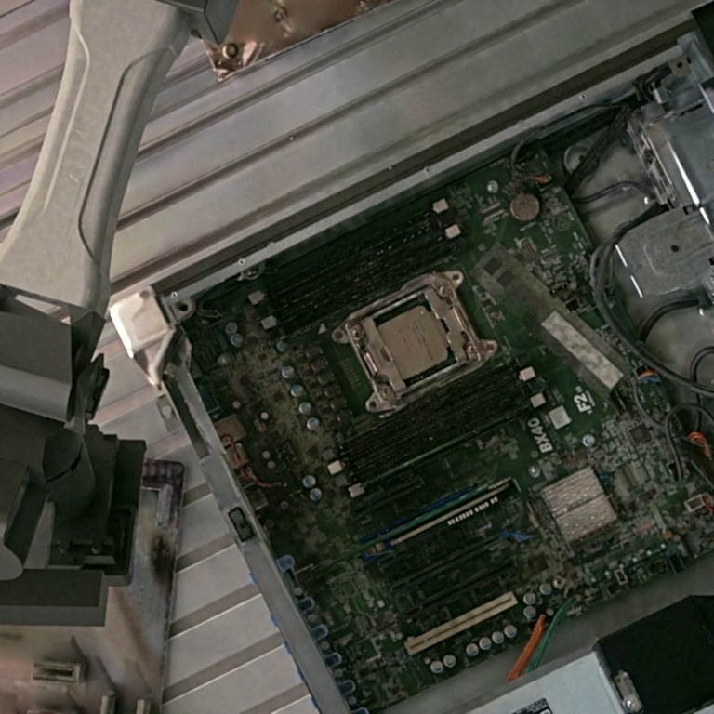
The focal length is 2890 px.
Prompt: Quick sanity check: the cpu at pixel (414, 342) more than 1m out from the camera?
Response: yes

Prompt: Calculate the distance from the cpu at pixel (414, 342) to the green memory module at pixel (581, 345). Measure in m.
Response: roughly 0.12m

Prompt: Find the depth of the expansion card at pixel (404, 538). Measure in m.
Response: roughly 1.99m

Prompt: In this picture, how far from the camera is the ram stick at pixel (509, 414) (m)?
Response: roughly 2.02m

